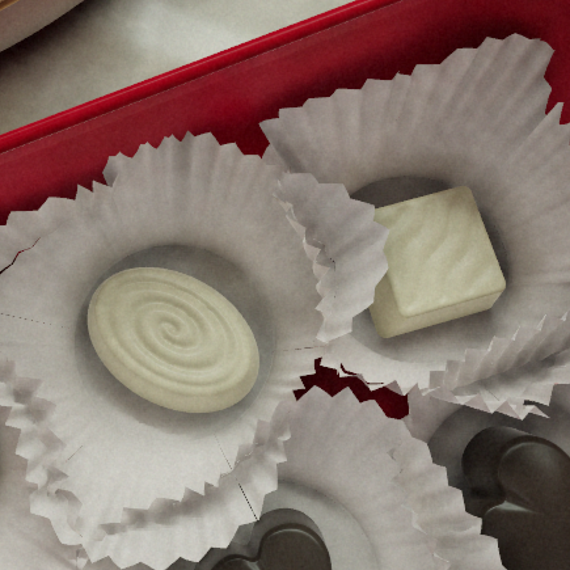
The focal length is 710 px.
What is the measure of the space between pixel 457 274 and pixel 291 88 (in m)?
0.051

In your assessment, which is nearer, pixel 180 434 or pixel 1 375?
pixel 1 375

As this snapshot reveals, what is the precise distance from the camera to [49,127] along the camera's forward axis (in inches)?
3.97

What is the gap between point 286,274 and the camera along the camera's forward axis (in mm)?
154

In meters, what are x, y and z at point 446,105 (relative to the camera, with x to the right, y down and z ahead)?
(0.033, -0.038, 0.153)

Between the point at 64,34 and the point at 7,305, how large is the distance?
73 millimetres

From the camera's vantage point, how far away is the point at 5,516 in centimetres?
13.6

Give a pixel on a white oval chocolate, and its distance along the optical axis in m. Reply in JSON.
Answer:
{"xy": [180, 355], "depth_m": 0.139}

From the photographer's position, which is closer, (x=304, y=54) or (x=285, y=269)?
(x=304, y=54)

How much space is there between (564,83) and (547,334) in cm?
4.8

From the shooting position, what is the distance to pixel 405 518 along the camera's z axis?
0.140 m

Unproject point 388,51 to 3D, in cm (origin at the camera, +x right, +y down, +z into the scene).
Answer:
(2.0, -4.5, 14.1)

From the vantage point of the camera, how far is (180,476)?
5.50 inches

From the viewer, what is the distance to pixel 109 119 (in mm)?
111

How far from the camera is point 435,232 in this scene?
0.152 meters

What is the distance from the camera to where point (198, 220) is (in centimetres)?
15.2

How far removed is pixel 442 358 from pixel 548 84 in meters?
0.060

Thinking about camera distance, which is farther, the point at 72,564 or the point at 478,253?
the point at 478,253
